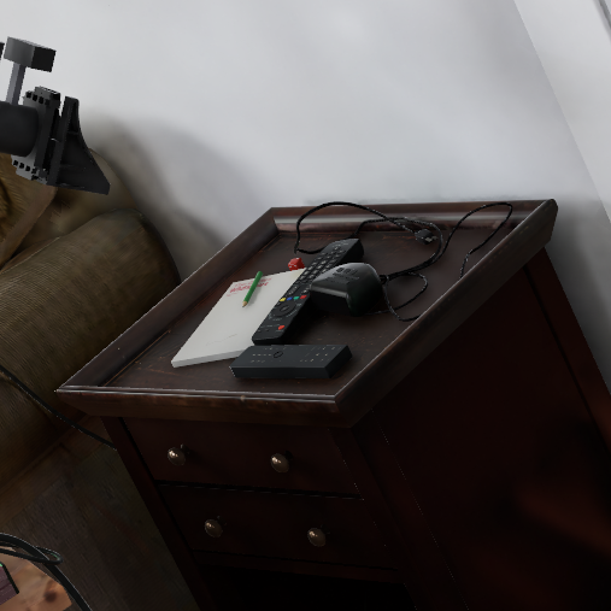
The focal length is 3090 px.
Which is closer to where the photo was taken from, pixel column 169, row 580 or pixel column 385, row 495? Answer: Pixel column 385, row 495, it seems.
Depth estimate for the black cord @ column 423, row 234, please. Answer: 12.4 ft, roughly.
From where this photo was taken, how far away is pixel column 107, row 451? Answer: I'd estimate 13.9 ft.
How far is pixel column 116, row 115 from where the picture was taken? Answer: The depth is 13.9 ft.
How far does pixel column 37, row 36 lie from the point of view of this shot? Answer: 14.0 ft or so.
Depth to pixel column 321, row 515, please. Answer: 12.0 ft or so.
Tell me the distance between the camera and pixel column 242, row 203. Answer: Close to 13.7 ft.
